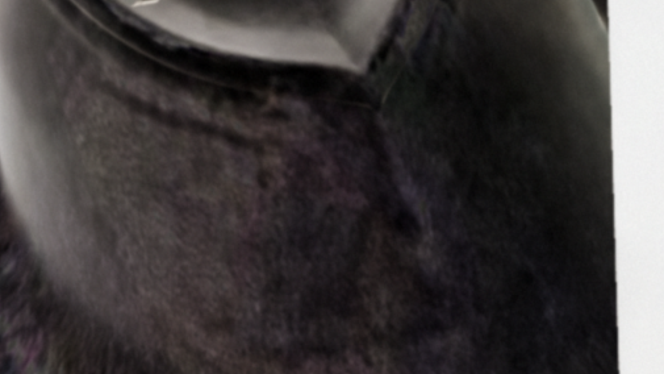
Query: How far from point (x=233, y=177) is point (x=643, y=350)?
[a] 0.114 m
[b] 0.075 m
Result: [a]
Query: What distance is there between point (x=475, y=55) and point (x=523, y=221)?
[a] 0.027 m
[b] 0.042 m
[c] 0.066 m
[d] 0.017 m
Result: [b]
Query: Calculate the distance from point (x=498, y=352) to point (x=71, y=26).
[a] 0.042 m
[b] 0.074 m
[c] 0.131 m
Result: [c]
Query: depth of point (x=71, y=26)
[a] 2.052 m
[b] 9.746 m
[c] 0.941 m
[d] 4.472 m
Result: [c]
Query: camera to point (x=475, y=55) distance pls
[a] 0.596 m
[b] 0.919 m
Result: [b]
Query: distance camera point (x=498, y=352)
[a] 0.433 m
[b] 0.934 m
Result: [b]
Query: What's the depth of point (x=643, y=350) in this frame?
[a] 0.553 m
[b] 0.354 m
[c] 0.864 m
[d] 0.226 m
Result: [c]
